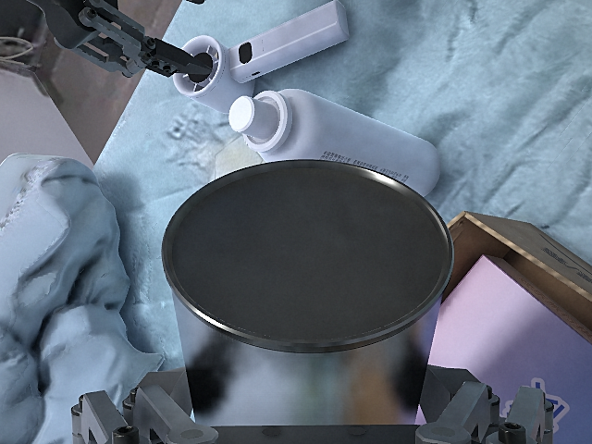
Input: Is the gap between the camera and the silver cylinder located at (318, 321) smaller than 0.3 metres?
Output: yes
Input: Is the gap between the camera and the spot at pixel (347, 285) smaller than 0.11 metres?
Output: no
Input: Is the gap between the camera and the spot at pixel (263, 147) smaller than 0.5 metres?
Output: yes
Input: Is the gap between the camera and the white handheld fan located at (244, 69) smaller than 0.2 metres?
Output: no
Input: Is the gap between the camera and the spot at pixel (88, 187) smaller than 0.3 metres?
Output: no
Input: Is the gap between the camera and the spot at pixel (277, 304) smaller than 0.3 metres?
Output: yes
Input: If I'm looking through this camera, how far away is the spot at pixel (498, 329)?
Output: 0.331 metres
